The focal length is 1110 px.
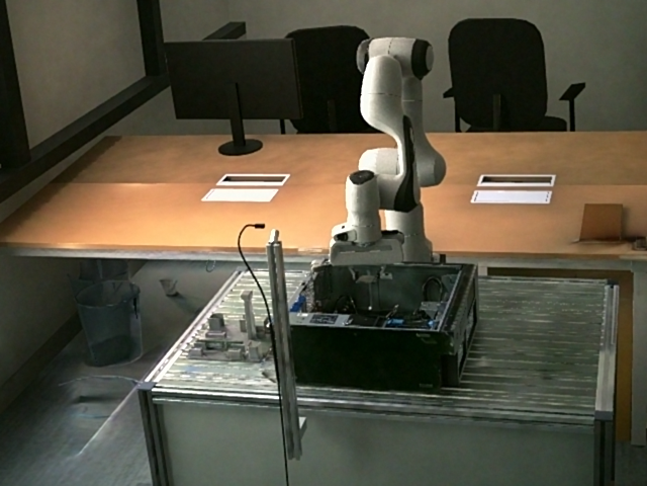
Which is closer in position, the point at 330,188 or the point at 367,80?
the point at 367,80

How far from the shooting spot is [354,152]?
4721 mm

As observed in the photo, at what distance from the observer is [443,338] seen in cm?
267.5

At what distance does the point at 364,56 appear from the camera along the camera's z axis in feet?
10.089

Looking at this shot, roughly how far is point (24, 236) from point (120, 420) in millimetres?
800

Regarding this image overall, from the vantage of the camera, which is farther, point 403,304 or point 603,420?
point 403,304

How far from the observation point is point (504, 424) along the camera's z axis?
263.8cm

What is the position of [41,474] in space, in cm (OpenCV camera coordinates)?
(-101.3, 83.1, 400.1)

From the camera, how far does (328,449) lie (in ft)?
9.242

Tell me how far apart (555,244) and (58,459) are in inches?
77.02

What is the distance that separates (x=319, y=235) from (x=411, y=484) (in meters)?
1.345

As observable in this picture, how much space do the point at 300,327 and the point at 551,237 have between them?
1.293m

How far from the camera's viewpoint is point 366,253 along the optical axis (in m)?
2.986

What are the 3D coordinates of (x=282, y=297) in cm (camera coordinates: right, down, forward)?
(-9.4, 12.4, 254.7)

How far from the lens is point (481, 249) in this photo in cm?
370.8

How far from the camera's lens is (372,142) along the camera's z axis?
481.5 cm

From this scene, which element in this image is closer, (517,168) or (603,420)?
(603,420)
